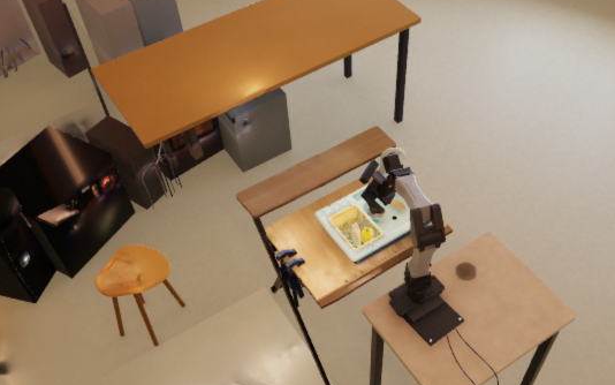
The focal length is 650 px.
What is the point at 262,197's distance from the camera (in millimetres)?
2468

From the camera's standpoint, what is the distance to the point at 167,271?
2.755 m

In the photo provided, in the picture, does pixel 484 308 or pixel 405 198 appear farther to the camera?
pixel 484 308

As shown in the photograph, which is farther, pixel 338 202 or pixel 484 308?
pixel 338 202

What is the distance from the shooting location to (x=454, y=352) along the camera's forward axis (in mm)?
2138

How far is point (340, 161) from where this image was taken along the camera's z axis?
8.416 feet

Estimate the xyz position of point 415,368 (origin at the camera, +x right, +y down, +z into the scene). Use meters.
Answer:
(0.353, 0.576, 2.110)

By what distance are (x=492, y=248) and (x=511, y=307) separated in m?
0.253

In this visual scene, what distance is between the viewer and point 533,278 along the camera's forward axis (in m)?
2.304

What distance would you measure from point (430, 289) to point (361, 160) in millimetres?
598

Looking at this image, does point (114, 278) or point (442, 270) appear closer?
point (442, 270)

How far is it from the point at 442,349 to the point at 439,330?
0.069 m

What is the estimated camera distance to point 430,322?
7.238 ft

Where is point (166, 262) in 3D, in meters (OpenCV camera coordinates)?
(-0.600, 0.297, 2.786)

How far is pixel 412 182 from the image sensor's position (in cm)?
204.7

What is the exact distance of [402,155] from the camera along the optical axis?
2373 millimetres

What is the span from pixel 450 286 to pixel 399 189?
0.470m

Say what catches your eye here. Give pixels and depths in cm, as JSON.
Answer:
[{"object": "yellow dish rack", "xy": [334, 221], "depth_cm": 239.0}, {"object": "stool", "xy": [146, 271], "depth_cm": 276.1}, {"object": "blue clamp", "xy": [294, 282], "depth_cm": 240.9}]
